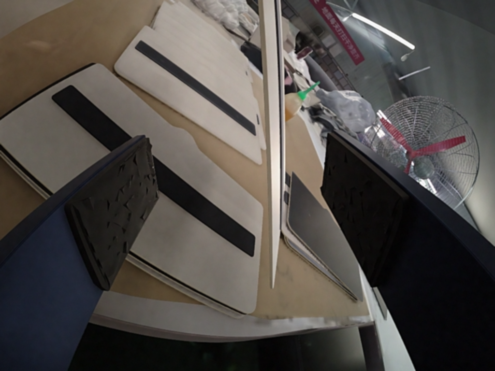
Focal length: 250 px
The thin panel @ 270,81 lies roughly 44 millimeters from the fingertips.
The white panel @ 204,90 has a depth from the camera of 388 millimeters.
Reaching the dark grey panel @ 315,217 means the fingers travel 139 millimeters right, 224 millimeters down and 304 millimeters forward.
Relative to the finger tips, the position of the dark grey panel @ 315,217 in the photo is lower.
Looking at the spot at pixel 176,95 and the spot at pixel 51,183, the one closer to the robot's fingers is the spot at pixel 51,183.
